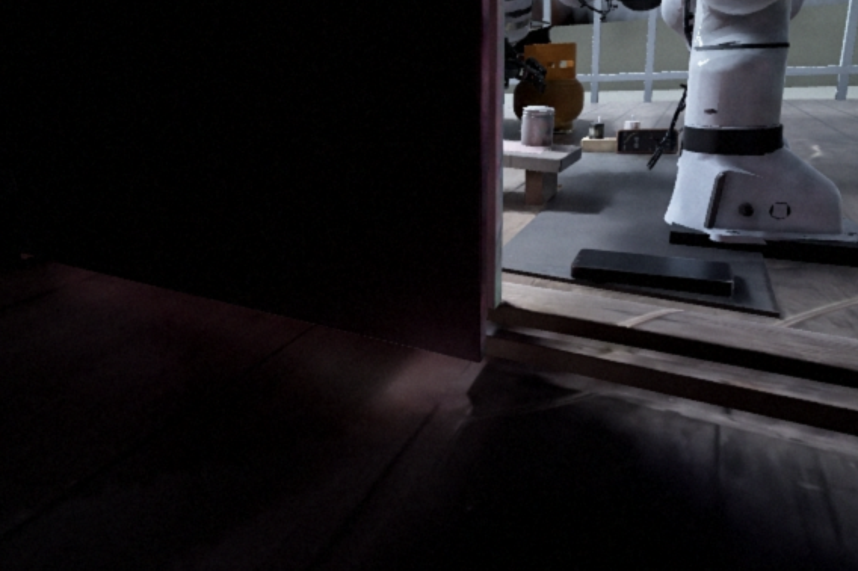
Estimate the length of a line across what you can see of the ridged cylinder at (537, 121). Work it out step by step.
Physical size ~ 7.5 cm
Edge pixels: (537, 105), (537, 146)
Size in the image = 146 - 105 = 41 px
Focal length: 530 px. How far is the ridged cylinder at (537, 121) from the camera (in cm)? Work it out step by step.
Distance from the camera = focal length * physical size / size in the image = 530 * 7.5 / 41 = 97.0 cm
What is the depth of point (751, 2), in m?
0.598
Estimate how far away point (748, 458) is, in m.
0.329
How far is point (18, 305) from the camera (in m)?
0.613
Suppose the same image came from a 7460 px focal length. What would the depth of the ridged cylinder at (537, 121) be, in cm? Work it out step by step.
Distance from the camera = focal length * physical size / size in the image = 7460 * 7.5 / 41 = 1364.6 cm
